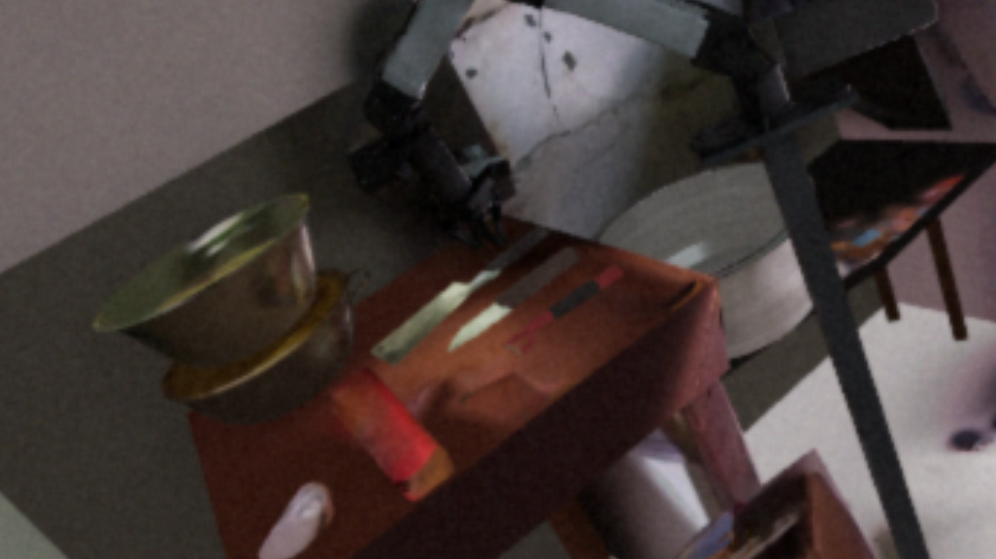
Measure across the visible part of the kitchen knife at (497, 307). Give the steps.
Real span ≈ 21.2 cm
Edges: (451, 342), (576, 250)
Span in pixels = sqrt((576 - 451)^2 + (342 - 250)^2) = 155 px
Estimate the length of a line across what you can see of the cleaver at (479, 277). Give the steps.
Real span ≈ 31.1 cm
Edges: (381, 358), (542, 227)
Span in pixels = sqrt((542 - 381)^2 + (358 - 227)^2) = 208 px
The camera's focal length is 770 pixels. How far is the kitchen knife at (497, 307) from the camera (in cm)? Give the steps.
Depth = focal length * real span / span in pixels = 770 * 21.2 / 155 = 105.3 cm
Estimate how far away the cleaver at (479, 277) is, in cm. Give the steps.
Depth = focal length * real span / span in pixels = 770 * 31.1 / 208 = 115.1 cm
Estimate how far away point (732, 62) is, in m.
0.917
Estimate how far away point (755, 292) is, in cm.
122.1
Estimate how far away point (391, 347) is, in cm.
108.9
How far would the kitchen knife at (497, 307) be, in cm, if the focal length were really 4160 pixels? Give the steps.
Depth = focal length * real span / span in pixels = 4160 * 21.2 / 155 = 569.0 cm
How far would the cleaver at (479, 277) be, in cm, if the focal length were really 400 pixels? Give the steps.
Depth = focal length * real span / span in pixels = 400 * 31.1 / 208 = 59.8 cm
